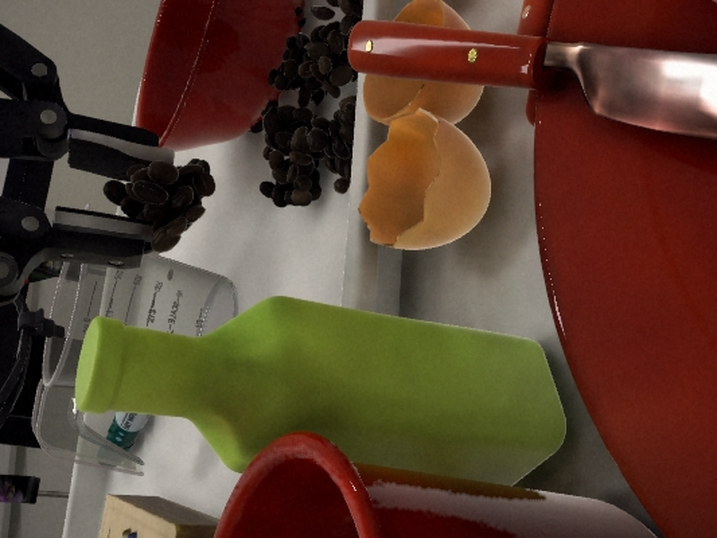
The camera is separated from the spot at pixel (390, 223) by 11.3 inches.
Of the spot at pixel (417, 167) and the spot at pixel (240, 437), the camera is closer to the spot at pixel (240, 437).
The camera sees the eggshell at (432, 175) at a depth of 11.5 inches.
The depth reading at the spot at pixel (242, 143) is 20.7 inches.
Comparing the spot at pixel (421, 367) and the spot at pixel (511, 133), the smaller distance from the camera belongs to the spot at pixel (421, 367).
